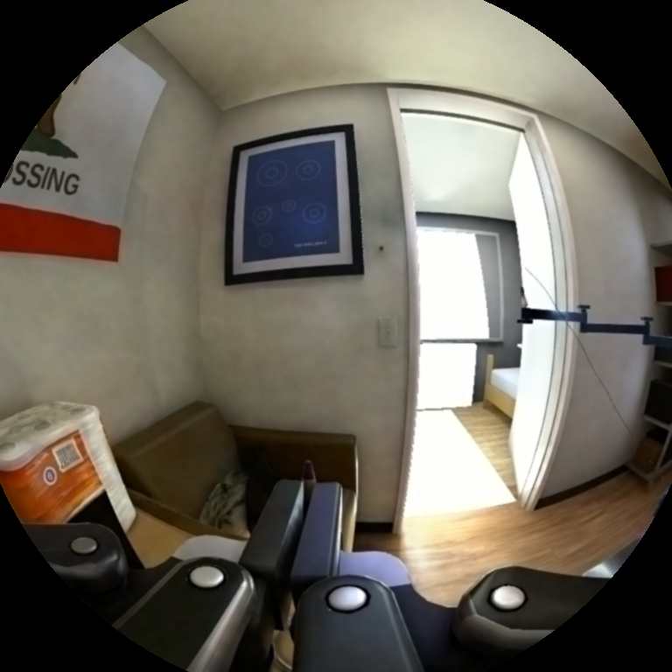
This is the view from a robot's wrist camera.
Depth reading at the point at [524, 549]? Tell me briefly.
The point at [524, 549] is at a depth of 0.737 metres.
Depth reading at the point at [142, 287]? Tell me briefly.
The point at [142, 287] is at a depth of 0.747 metres.
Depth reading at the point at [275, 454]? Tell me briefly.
The point at [275, 454] is at a depth of 1.058 metres.
